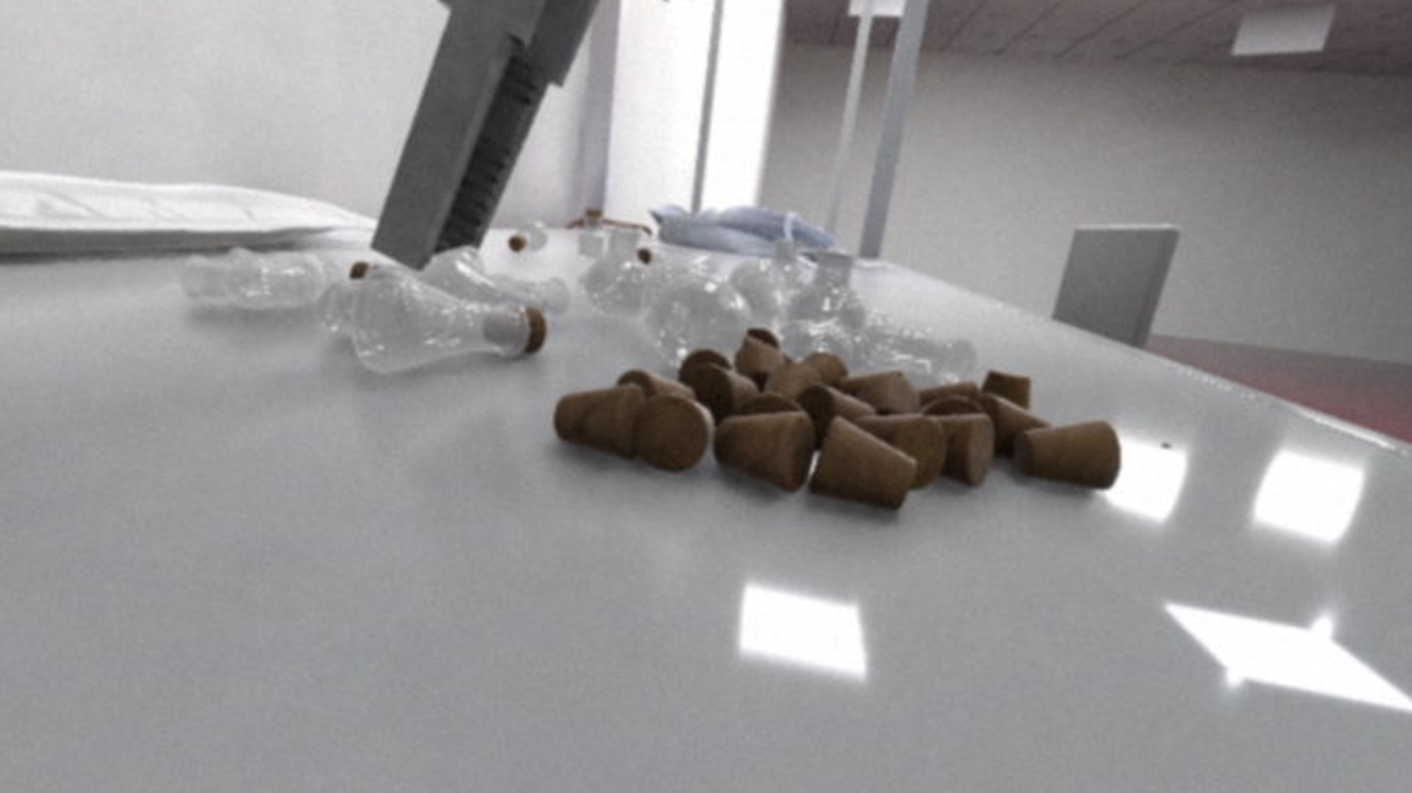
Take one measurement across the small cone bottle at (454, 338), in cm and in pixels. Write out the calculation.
Real size ≈ 2.9 cm
Edge pixels: (352, 311), (516, 355)
Size in pixels = √((516 − 352)² + (355 − 311)²) = 170 px
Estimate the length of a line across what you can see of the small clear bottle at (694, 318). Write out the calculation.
Real size ≈ 1.8 cm
Edge pixels: (648, 326), (747, 310)
Size in pixels = √((747 − 648)² + (326 − 310)²) = 100 px
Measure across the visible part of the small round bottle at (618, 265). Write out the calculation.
Real size ≈ 2.4 cm
Edge pixels: (609, 318), (626, 227)
Size in pixels = √((626 − 609)² + (318 − 227)²) = 93 px
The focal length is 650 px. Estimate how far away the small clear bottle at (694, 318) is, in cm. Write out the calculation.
Distance from the camera = focal length × real size ÷ size in pixels = 650 × 1.8 ÷ 100 = 11.7 cm
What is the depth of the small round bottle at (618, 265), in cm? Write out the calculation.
Distance from the camera = focal length × real size ÷ size in pixels = 650 × 2.4 ÷ 93 = 16.8 cm
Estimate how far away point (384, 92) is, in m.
0.473
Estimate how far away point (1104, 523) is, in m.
0.073
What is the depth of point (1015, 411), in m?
0.089
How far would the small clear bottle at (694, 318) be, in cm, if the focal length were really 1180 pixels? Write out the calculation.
Distance from the camera = focal length × real size ÷ size in pixels = 1180 × 1.8 ÷ 100 = 21.2 cm
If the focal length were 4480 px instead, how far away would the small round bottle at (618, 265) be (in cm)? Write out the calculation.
Distance from the camera = focal length × real size ÷ size in pixels = 4480 × 2.4 ÷ 93 = 115.6 cm
